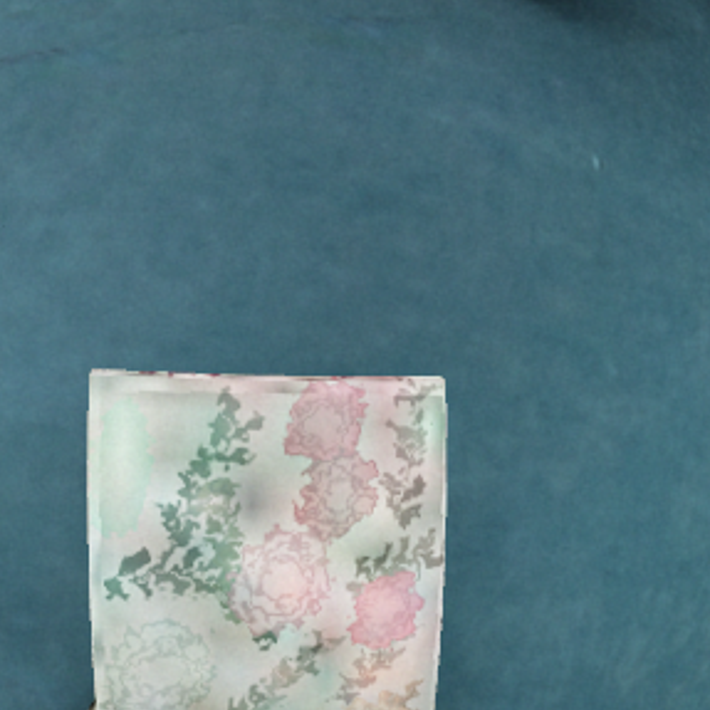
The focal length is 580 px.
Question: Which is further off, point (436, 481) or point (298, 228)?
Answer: The farther one is point (298, 228).

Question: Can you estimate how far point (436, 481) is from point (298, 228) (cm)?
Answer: The distance is about 13.5 cm.

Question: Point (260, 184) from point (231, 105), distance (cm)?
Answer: ~3.6 cm

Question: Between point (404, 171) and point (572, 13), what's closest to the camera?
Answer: Point (404, 171) sits closer.

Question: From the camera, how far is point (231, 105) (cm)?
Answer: The depth is 20.9 cm.

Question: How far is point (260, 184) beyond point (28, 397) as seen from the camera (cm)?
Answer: 2.8 cm behind.

